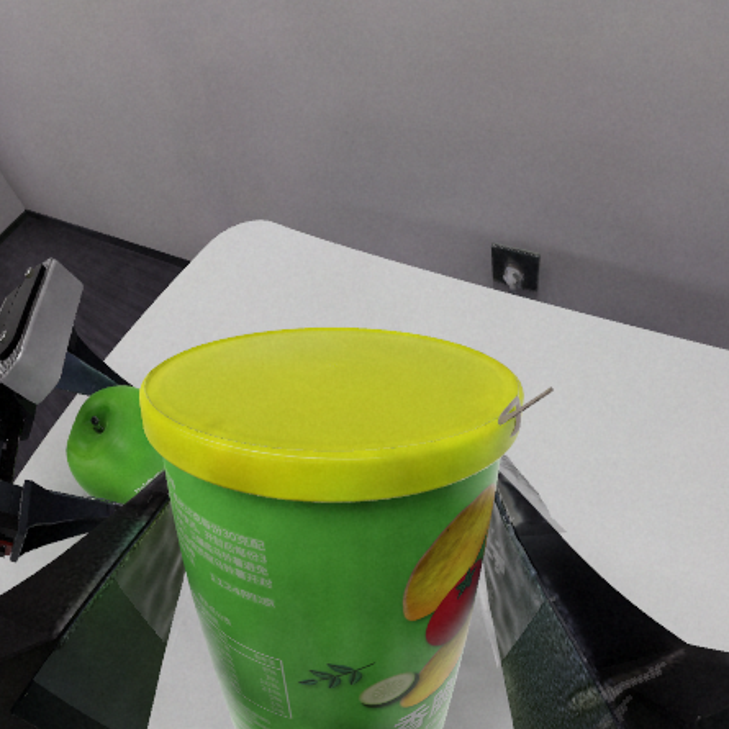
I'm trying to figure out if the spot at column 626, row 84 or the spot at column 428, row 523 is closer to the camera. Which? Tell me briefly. The nearer one is the spot at column 428, row 523.
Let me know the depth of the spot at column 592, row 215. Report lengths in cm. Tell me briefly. Depth: 57.7 centimetres.
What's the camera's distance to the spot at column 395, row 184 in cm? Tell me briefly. Depth: 74.1 centimetres.
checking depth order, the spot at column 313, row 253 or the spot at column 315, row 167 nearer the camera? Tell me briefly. Closer: the spot at column 313, row 253
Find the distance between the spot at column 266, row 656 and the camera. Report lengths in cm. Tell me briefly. I'd estimate 6.9 centimetres.
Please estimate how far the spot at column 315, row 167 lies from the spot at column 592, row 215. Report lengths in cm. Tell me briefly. It's about 50.9 centimetres.
